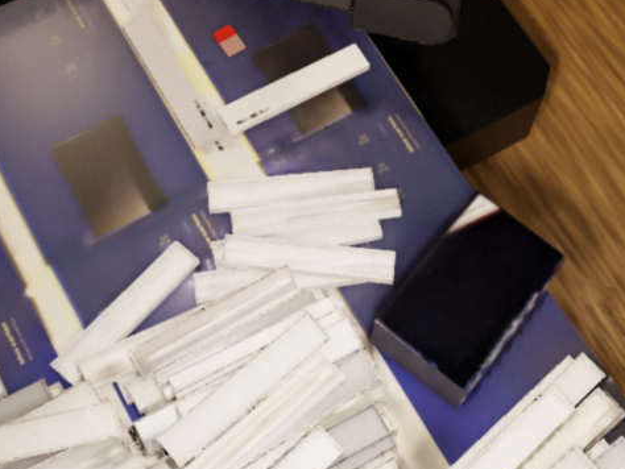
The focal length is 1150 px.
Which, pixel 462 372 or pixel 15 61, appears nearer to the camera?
pixel 462 372

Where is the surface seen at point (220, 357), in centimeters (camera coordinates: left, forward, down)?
(14.9, 189.2, 20.1)

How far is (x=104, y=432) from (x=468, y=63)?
1353mm

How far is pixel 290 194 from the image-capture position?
82.19 inches

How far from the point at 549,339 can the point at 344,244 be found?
395mm

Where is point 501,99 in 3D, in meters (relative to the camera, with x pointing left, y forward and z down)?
(-0.447, 2.689, -0.320)

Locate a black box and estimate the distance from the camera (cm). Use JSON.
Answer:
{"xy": [458, 312], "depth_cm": 188.6}

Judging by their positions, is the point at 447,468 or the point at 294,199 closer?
the point at 447,468

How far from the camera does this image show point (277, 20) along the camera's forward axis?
7.339 ft

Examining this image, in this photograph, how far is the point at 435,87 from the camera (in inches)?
106.21

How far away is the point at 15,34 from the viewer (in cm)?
221.1

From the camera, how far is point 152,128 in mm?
2138

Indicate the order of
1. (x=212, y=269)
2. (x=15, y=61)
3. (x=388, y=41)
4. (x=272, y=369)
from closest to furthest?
(x=272, y=369)
(x=212, y=269)
(x=15, y=61)
(x=388, y=41)

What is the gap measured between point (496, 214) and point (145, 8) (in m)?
0.808

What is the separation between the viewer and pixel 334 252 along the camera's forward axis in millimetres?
2025

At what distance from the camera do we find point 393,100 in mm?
2171

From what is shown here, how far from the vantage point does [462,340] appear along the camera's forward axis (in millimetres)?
1867

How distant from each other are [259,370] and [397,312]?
0.258 meters
